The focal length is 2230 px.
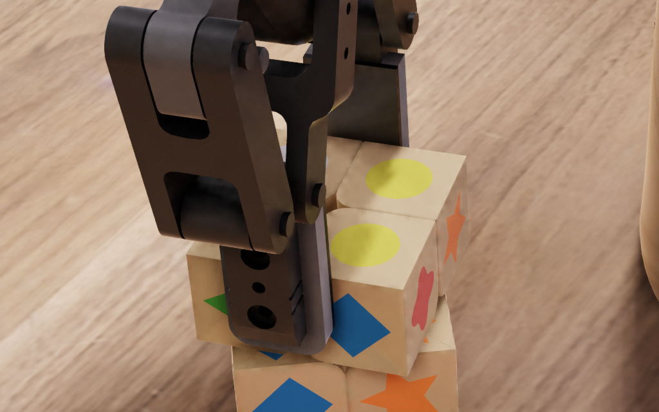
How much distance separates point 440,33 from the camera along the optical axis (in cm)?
65.3

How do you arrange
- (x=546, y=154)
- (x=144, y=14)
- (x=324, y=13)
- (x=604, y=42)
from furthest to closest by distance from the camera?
(x=604, y=42), (x=546, y=154), (x=324, y=13), (x=144, y=14)

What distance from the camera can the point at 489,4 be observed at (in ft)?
2.178

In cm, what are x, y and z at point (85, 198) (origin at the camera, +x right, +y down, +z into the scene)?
(-6.6, -0.2, 60.1)

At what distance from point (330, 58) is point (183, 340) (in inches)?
5.46

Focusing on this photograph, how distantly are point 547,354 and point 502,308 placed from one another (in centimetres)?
2.1

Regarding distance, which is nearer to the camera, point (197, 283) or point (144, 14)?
point (144, 14)

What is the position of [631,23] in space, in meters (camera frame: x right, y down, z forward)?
(0.088, -0.053, 0.651)

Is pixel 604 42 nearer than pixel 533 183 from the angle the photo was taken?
No

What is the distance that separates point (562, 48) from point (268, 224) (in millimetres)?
238

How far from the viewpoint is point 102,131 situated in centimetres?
62.5

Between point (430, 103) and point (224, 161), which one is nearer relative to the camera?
point (224, 161)

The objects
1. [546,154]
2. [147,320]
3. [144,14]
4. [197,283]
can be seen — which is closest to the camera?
[144,14]

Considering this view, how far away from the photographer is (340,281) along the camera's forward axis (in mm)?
472

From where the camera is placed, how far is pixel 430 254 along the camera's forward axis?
1.591 ft

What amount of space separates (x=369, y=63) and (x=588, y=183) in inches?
4.45

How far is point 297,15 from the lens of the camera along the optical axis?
429mm

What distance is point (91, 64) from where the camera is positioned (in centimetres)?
65.3

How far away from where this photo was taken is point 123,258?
57.9cm

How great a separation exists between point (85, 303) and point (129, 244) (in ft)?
0.083

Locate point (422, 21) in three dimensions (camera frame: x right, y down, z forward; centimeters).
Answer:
(2.7, -5.4, 65.9)

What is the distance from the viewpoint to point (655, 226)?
544 mm

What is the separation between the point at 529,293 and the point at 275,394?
0.301 ft
